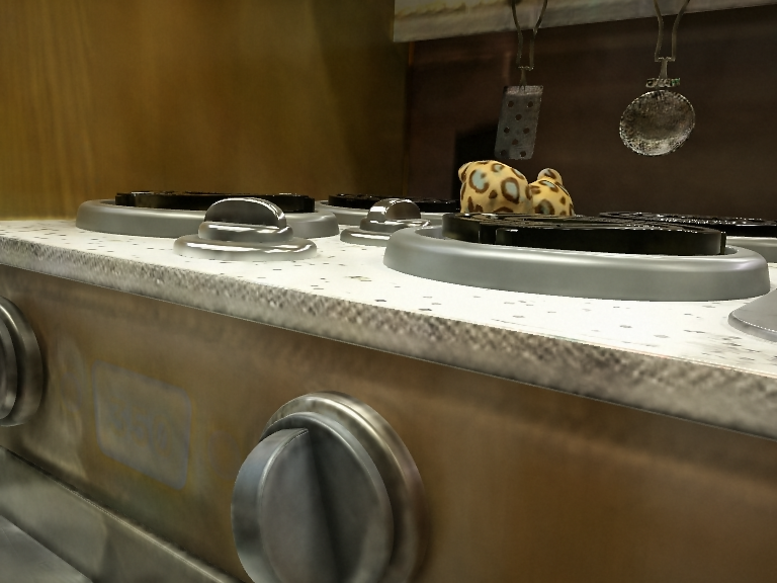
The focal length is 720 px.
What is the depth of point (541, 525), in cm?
16.0
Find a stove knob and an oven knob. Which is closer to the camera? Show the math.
Stove knob: at (249, 213), depth ≈ 26.9 cm
Oven knob: at (303, 459), depth ≈ 17.9 cm
Depths: 17.9 < 26.9
Closer to the camera: oven knob
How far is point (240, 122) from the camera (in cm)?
49.1
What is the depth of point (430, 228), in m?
0.29
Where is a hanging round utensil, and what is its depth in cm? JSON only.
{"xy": [644, 131], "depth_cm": 45.2}
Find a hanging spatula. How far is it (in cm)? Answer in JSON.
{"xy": [504, 141], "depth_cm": 50.5}
